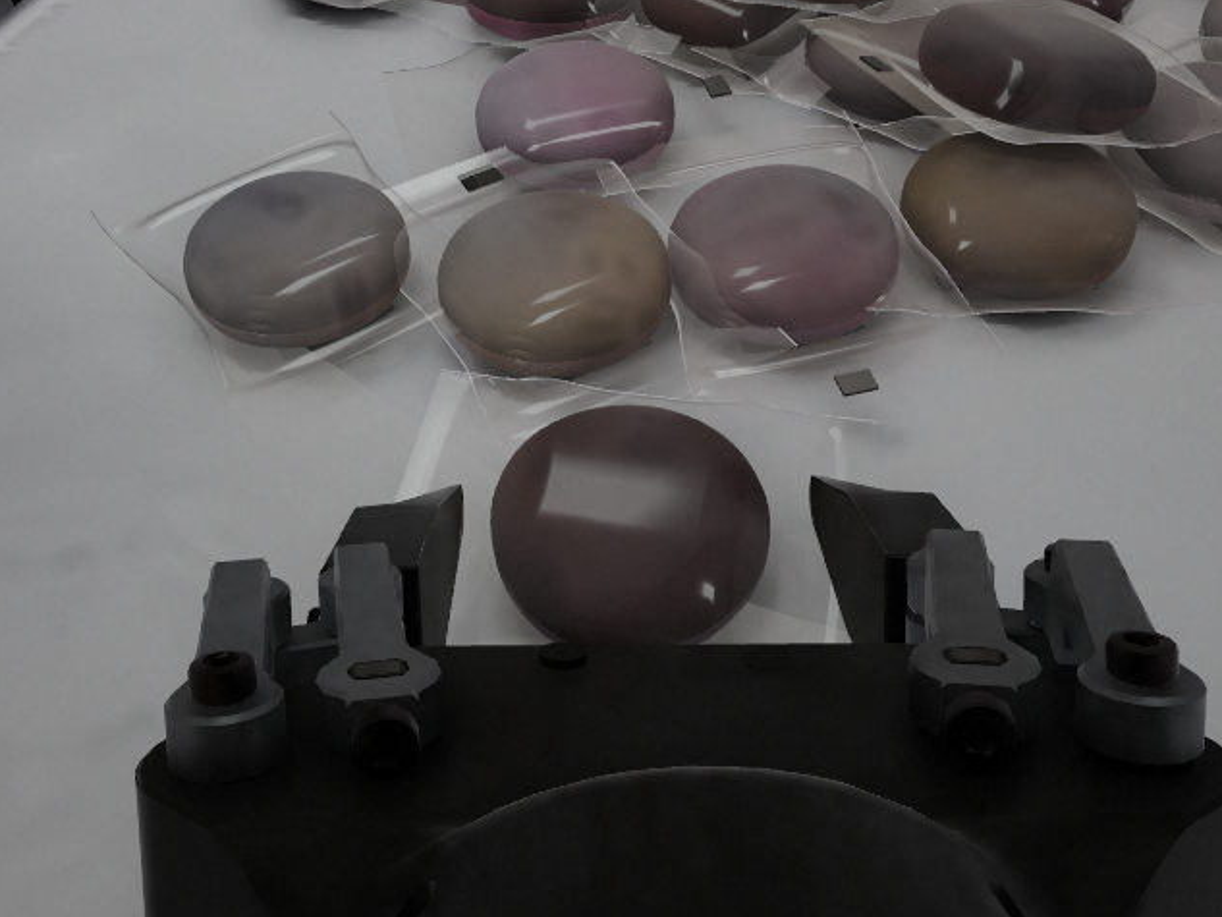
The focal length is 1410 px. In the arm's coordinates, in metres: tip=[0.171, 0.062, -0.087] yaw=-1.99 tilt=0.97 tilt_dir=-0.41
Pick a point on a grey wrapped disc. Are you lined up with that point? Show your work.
Grey wrapped disc: at (315, 296)
Going straight down, the gripper lands at: (636, 539)
Error right in the image ≈ -0.058 m
Error up in the image ≈ 0.045 m
Image right, in the arm's axes = (cos(yaw), sin(yaw)) = (cos(-1.99), sin(-1.99)) = (-0.407, -0.913)
Image up, in the arm's axes = (-sin(yaw), cos(yaw)) = (0.913, -0.407)
Move = error right × image right + error up × image up = -0.058 × (-0.407, -0.913) + 0.045 × (0.913, -0.407) = (0.065, 0.035) m
Goal = tip + move = (0.171, 0.062) + (0.065, 0.035) = (0.236, 0.097) m
Distance to move = √(0.065² + 0.035²) = 0.074 m
Lined up (within 0.02 m)? 0.074 ≥ 0.02, so no
